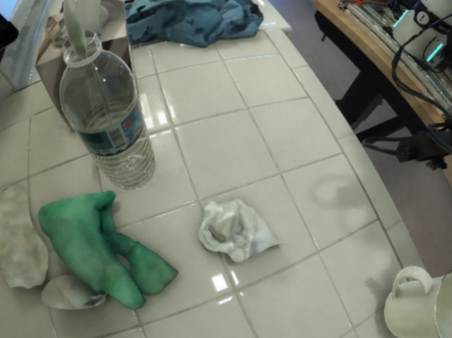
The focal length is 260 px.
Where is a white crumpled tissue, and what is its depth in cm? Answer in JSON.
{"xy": [255, 236], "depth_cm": 28.8}
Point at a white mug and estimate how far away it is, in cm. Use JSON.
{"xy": [422, 320], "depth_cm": 20.9}
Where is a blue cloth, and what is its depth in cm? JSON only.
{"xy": [169, 13], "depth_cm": 35.8}
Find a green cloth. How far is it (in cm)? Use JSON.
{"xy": [87, 248], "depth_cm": 21.1}
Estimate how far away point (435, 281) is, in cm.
22.4
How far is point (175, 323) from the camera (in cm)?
23.8
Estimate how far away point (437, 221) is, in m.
1.54
